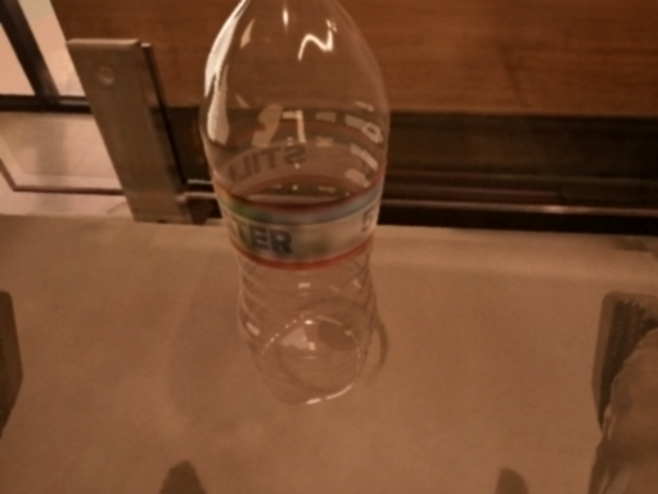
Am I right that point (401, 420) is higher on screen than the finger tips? no
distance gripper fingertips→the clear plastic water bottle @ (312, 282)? 3.8 cm
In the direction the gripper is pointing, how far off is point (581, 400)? 8.7 cm
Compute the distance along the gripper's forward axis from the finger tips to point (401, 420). 7.8 cm
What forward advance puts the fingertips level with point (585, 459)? 6.1 cm
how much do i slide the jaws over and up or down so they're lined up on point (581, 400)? 14.0 cm right, 7.7 cm down
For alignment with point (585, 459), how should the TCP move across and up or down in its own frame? 12.8 cm right, 9.2 cm down
